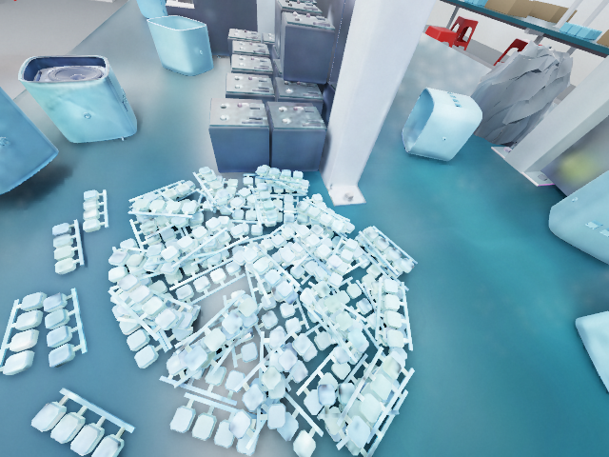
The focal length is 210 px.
What's the distance to the blue shell at (432, 124) from the camera position? [cm]
Answer: 28.8 centimeters
Do you think the blue speaker box at (59, 88) or the spot at pixel (473, 390) is closer to the camera?
Answer: the spot at pixel (473, 390)
Which one is farther, camera-wise: the white pillar at (381, 44) or the button strip at (67, 431)?
Answer: the white pillar
What's the camera's distance to the spot at pixel (270, 73)? [cm]
Answer: 31.3 centimeters
For this image, determine the depth of the spot at pixel (286, 187). [cm]
Answer: 23.2 centimeters
Camera distance of the spot at pixel (2, 388)? [cm]
Answer: 12.4 centimeters
